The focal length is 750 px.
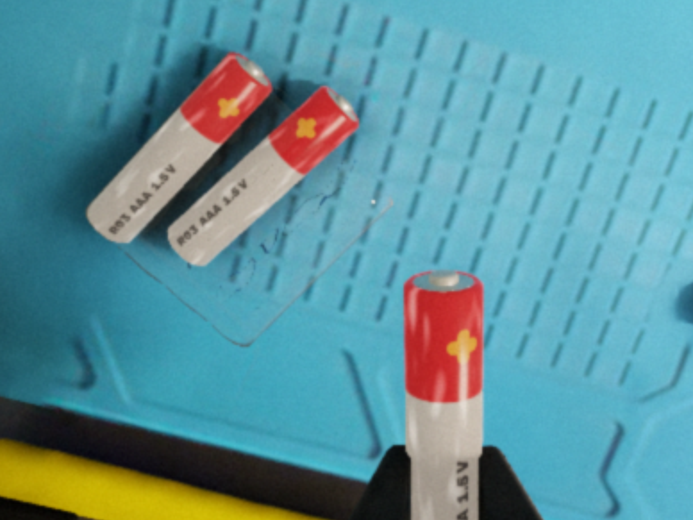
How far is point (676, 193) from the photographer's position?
149 mm

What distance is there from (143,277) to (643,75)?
111 millimetres

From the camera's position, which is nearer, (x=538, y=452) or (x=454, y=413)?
(x=454, y=413)

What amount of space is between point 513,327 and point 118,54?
98 mm

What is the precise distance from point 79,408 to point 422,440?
0.335ft

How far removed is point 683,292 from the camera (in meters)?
0.157

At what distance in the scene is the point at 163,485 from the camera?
17.9 centimetres

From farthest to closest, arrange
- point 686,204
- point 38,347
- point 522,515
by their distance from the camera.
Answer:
point 38,347 → point 686,204 → point 522,515

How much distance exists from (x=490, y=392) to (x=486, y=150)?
0.180 ft

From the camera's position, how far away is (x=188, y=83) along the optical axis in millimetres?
149

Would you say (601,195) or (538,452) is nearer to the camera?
(601,195)

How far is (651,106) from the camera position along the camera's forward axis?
143 mm

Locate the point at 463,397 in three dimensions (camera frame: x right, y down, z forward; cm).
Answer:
(1.5, 1.7, 9.7)

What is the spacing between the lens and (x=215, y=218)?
14.8cm

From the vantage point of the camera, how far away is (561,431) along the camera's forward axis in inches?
6.71

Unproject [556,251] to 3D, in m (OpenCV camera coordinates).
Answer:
(0.044, -0.002, 0.155)

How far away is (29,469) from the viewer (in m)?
0.174
